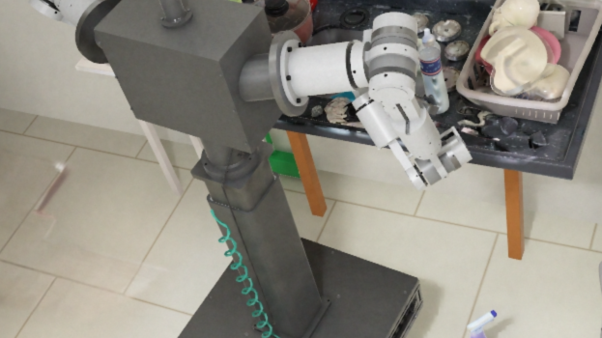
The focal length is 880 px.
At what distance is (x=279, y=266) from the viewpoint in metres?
2.26

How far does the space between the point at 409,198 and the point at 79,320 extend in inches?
51.06

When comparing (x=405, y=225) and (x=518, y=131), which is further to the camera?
(x=405, y=225)

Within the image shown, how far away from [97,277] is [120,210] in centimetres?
32.9

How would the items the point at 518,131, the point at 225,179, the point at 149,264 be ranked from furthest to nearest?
the point at 149,264
the point at 518,131
the point at 225,179

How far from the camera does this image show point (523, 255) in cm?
302.7

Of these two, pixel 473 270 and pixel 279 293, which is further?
pixel 473 270

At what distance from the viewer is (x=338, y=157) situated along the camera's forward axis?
133.01 inches

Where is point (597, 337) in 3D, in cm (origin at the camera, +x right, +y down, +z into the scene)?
(93.3, 53.0, 276.8)

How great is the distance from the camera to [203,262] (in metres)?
3.30

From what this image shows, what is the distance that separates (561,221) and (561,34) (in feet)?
2.98

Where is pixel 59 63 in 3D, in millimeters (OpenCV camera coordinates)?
(-1004, -440, 3678)

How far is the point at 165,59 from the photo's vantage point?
68.39 inches

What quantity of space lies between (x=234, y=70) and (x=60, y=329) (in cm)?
186.9

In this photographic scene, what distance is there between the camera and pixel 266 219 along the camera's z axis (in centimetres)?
213.7

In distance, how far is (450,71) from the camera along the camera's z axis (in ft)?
7.92

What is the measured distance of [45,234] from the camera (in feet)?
11.68

